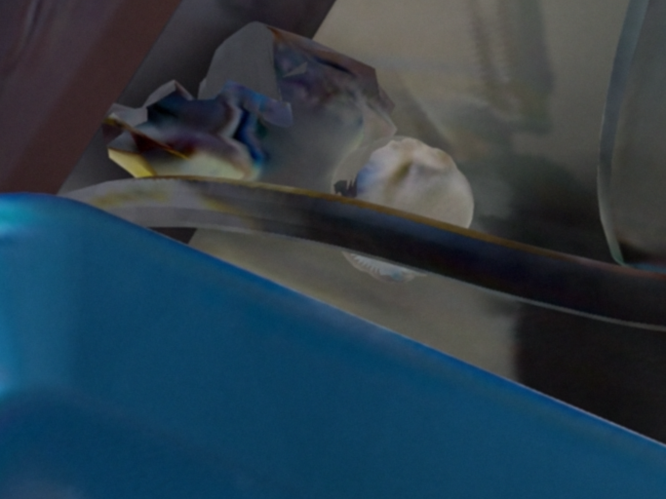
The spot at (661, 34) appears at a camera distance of forty-eight centimetres.
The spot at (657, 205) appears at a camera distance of fifty-one centimetres.
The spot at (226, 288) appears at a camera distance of forty-six centimetres.
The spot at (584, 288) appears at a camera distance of fifty centimetres.
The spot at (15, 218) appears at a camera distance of forty-seven centimetres.
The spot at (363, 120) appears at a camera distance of fifty-nine centimetres.
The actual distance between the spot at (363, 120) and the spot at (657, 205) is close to ten centimetres.
